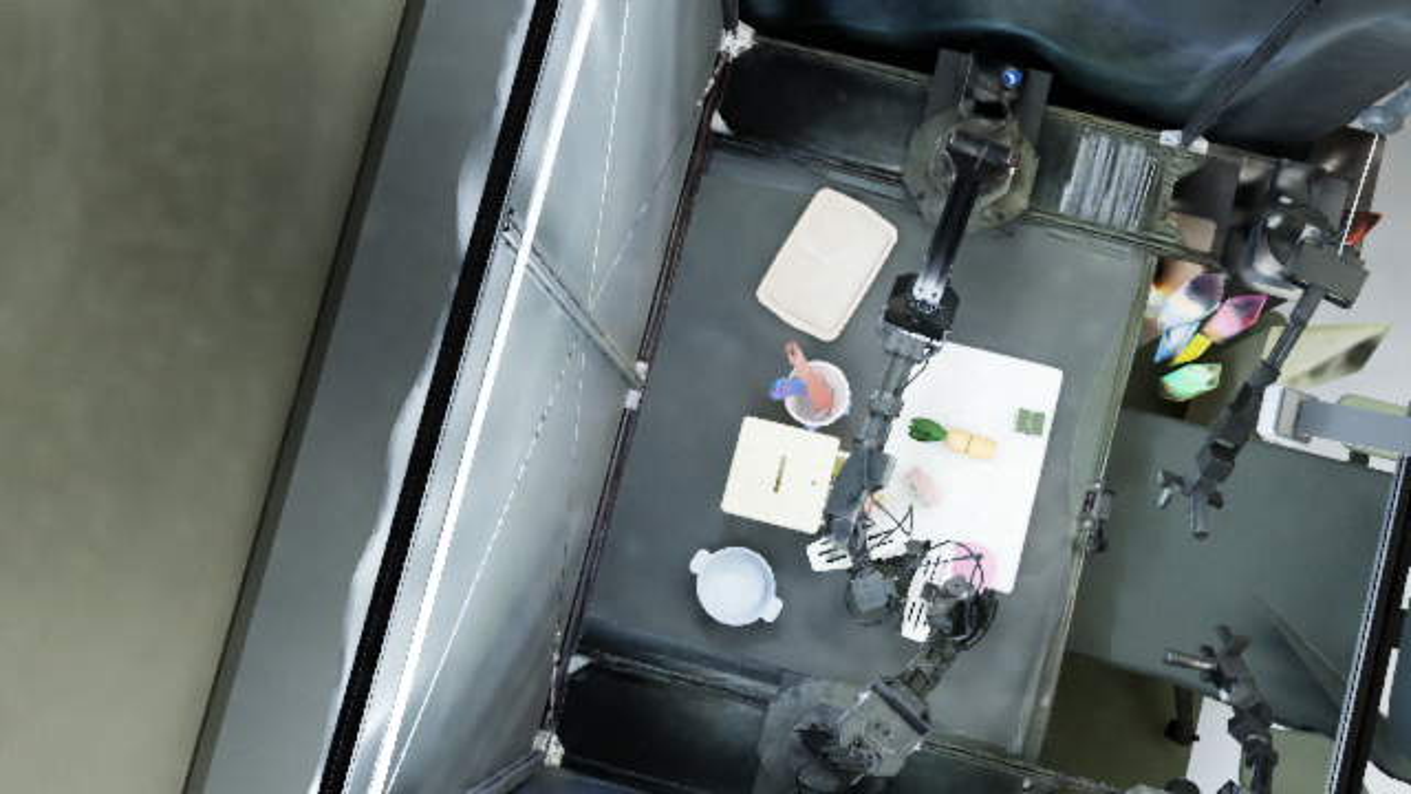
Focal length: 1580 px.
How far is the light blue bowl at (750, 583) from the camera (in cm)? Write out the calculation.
Real span ≈ 12.1 cm
Opposite edges: (733, 547), (739, 624)
Span in the image = √((739 - 733)² + (624 - 547)²) = 77 px
Distance = focal length · real span / span in the image = 1580 · 12.1 / 77 = 248.3 cm
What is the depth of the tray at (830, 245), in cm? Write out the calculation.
Real span ≈ 22.7 cm
Opposite edges: (790, 323), (864, 205)
Span in the image = √((864 - 790)² + (323 - 205)²) = 139 px
Distance = focal length · real span / span in the image = 1580 · 22.7 / 139 = 258.0 cm
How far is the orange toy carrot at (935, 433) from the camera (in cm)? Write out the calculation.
Real span ≈ 9.5 cm
Opposite edges: (910, 425), (967, 443)
Span in the image = √((967 - 910)² + (443 - 425)²) = 60 px
Distance = focal length · real span / span in the image = 1580 · 9.5 / 60 = 250.2 cm
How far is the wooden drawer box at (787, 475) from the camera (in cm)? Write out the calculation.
Real span ≈ 15.2 cm
Opposite edges: (732, 462), (828, 486)
Span in the image = √((828 - 732)² + (486 - 462)²) = 99 px
Distance = focal length · real span / span in the image = 1580 · 15.2 / 99 = 242.6 cm
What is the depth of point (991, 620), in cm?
243.8
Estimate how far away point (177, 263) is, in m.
2.54
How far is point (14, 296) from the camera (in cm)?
207.3
